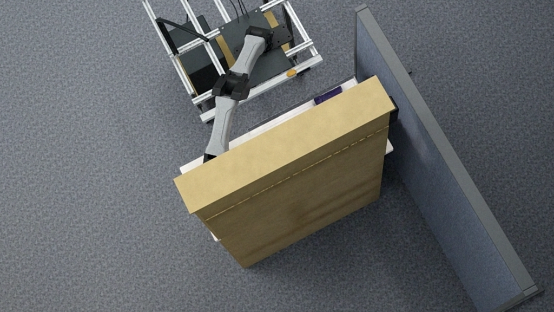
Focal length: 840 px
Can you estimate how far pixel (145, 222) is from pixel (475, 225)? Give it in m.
1.43 m

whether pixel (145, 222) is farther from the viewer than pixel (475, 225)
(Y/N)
Y

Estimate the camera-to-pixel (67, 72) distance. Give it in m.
3.63 m

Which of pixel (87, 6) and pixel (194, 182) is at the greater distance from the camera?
pixel (87, 6)

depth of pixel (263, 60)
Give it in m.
2.87 m

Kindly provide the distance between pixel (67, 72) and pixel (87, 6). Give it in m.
0.32 m

